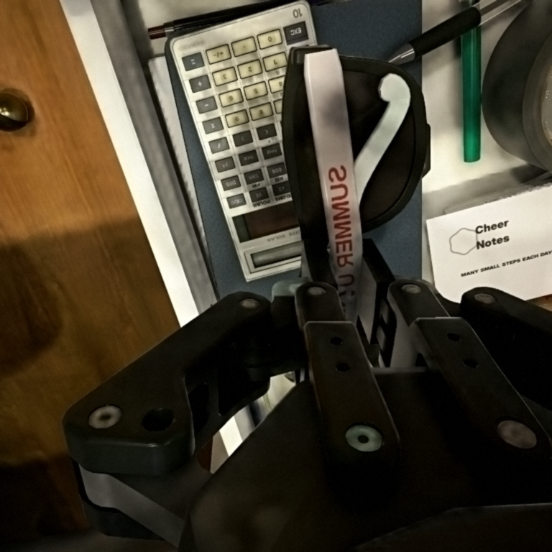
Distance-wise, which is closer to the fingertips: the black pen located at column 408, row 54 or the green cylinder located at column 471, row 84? the black pen
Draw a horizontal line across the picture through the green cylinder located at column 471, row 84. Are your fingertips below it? yes
